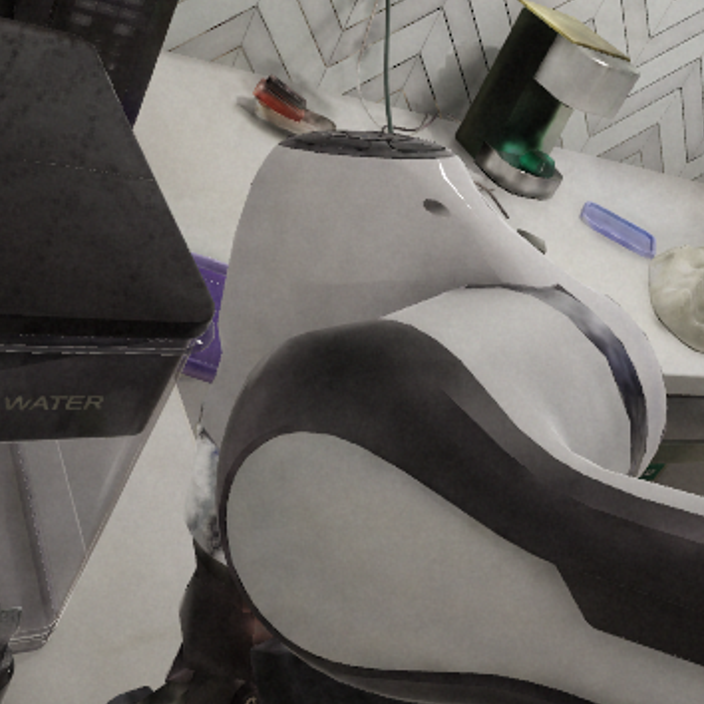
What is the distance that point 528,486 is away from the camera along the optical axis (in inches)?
8.54

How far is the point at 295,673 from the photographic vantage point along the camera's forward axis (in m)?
0.33

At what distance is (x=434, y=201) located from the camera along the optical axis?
1.060ft

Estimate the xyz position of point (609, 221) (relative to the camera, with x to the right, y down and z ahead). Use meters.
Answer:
(0.437, -0.223, 1.529)

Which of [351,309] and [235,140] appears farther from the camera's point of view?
[235,140]

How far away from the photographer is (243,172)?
111.9 cm

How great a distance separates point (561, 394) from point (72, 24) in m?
0.67

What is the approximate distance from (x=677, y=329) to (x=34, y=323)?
1084 mm

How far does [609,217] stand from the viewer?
154.5 cm

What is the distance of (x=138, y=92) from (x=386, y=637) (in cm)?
72.8

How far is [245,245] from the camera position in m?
0.34

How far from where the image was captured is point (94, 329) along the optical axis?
1.275 feet

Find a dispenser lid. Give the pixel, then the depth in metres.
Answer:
(16,253), 0.392 metres

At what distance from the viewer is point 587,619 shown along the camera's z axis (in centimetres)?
21.2

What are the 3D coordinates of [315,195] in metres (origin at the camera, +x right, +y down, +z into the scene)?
(-0.013, -0.056, 0.321)

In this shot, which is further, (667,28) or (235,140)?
(667,28)

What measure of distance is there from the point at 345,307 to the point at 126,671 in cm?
33.7

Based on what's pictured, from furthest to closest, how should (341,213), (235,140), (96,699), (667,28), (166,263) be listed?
1. (667,28)
2. (235,140)
3. (96,699)
4. (166,263)
5. (341,213)

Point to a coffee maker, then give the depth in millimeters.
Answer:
(520,116), 1426 millimeters
